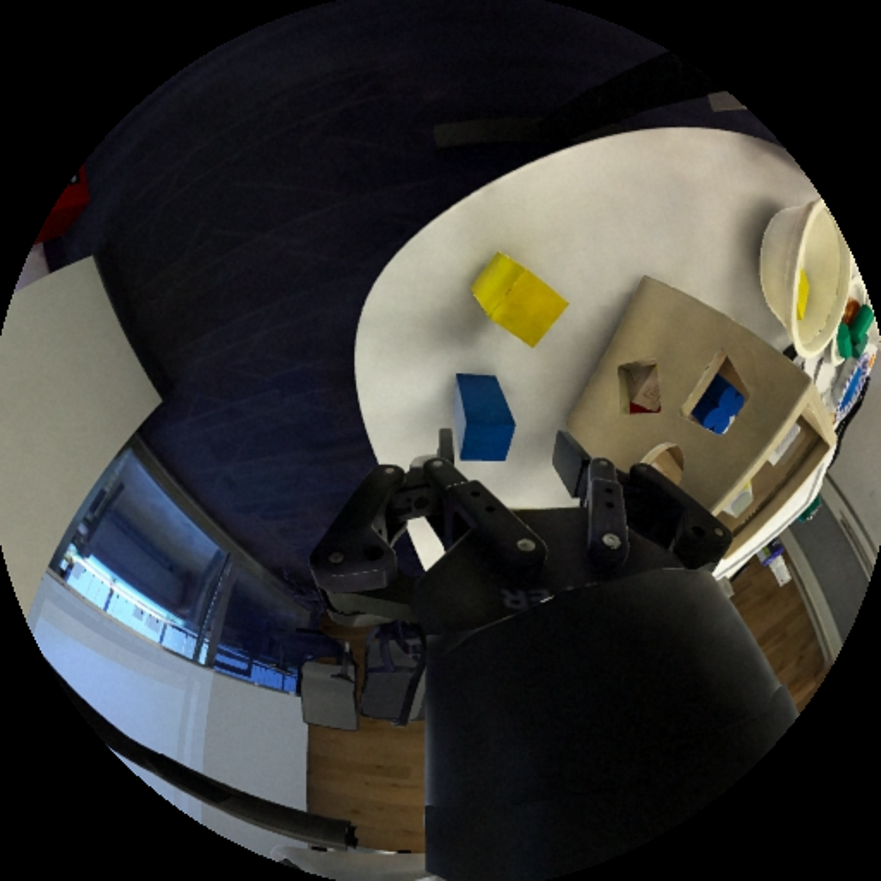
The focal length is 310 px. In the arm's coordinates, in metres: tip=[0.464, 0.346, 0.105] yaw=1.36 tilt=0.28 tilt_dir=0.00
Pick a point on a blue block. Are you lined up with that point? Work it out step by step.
Blue block: pixel (482, 443)
Going straight down, the gripper lands at: (501, 434)
Gap right in the image: about -0.011 m
Gap up in the image: about -0.006 m
Image right, in the arm's axes = (cos(yaw), sin(yaw)) = (cos(1.36), sin(1.36)) = (0.209, 0.978)
Image up, in the arm's axes = (-sin(yaw), cos(yaw)) = (-0.978, 0.209)
Move = gap right * image right + gap up * image up = -0.011 * (0.209, 0.978) + (-0.006) * (-0.978, 0.209) = (0.004, -0.012) m
Target = tip + move = (0.464, 0.346) + (0.004, -0.012) = (0.468, 0.334) m
Distance to move = sqrt(0.004^2 + (-0.012)^2) = 0.013 m
Lined up (within 0.02 m)? 0.013 < 0.02, so yes
